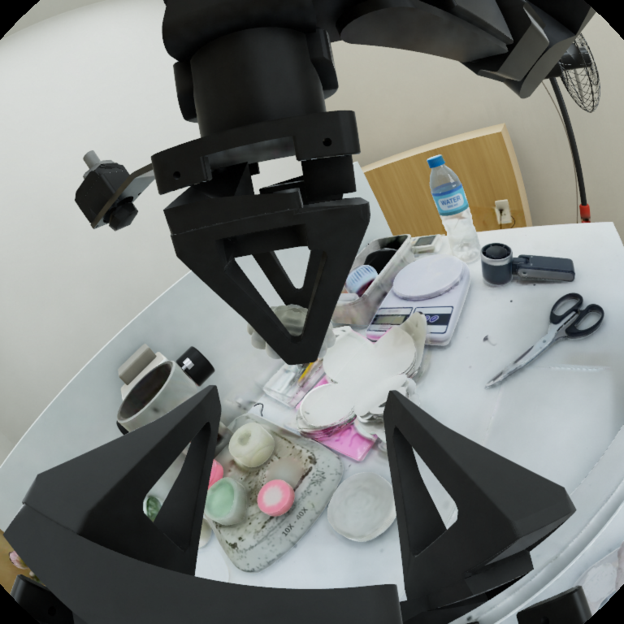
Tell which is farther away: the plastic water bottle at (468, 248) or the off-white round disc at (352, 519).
The plastic water bottle.
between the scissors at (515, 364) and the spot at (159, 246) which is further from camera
The spot at (159, 246).
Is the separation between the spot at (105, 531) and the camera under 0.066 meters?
Yes.
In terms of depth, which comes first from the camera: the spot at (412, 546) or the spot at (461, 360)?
The spot at (412, 546).
